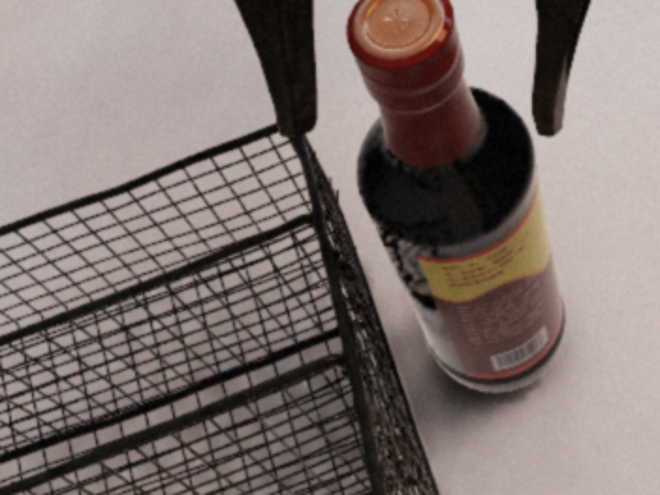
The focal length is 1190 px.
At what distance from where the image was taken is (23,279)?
0.635 meters

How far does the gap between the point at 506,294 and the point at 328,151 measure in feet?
0.653

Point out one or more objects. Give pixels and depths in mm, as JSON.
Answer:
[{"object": "dark soy sauce bottle", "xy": [471, 251], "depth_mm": 410}]

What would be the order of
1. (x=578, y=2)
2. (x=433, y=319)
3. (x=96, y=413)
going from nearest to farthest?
1. (x=578, y=2)
2. (x=433, y=319)
3. (x=96, y=413)

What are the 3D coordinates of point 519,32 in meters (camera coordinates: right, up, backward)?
(0.099, 0.112, -0.626)

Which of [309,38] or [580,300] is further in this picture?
[580,300]

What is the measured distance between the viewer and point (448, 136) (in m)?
0.375

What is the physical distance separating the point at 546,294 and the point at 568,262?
8.9 centimetres

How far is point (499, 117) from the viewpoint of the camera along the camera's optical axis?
405mm

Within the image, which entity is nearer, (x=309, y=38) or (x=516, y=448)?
(x=309, y=38)

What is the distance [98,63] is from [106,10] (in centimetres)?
3.7

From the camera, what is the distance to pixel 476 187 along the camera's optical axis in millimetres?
394

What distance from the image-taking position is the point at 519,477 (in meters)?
0.526

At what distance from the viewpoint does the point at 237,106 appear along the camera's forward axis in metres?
0.650

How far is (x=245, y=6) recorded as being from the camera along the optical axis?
1.197ft

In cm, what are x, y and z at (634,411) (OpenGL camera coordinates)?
(13.4, -7.2, -52.6)

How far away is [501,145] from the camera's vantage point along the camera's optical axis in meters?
0.398

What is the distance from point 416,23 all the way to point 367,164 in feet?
0.265
